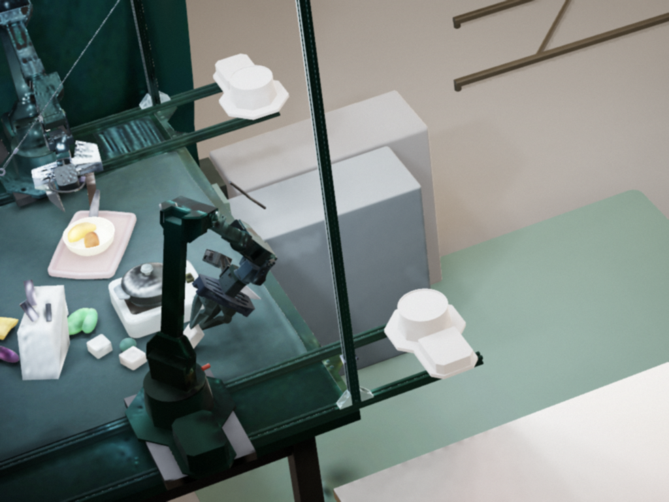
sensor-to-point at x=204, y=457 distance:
13.6 ft
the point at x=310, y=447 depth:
14.3 ft
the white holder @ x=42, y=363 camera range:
14.7 ft
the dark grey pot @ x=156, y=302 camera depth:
14.9 ft
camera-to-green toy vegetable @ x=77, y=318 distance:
15.0 ft
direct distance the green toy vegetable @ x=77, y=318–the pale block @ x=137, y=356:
0.6 ft
